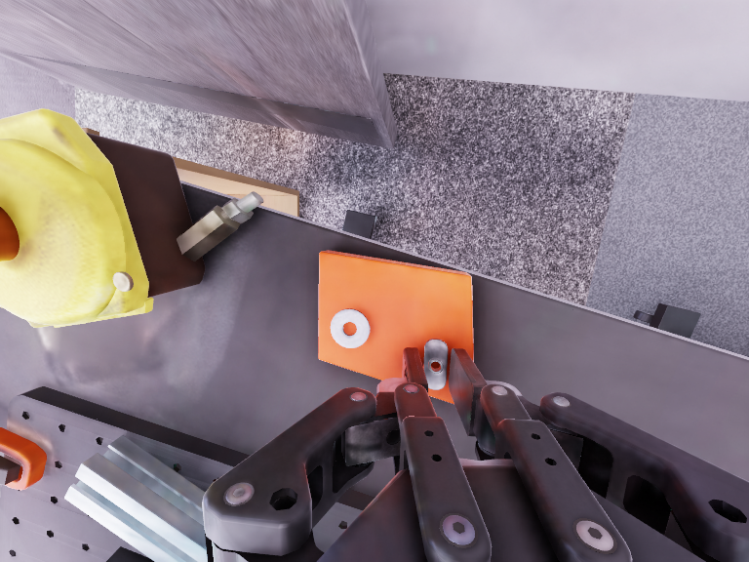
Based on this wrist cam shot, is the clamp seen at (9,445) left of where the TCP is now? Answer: yes
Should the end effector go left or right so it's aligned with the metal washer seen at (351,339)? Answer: left
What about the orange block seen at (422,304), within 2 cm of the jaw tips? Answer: no
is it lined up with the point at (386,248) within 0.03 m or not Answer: no
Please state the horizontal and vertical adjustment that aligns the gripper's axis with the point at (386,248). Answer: left 0.9 in, up 2.1 in
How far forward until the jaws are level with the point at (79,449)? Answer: approximately 1.0 in
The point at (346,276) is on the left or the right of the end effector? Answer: left
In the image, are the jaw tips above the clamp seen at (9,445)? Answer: yes
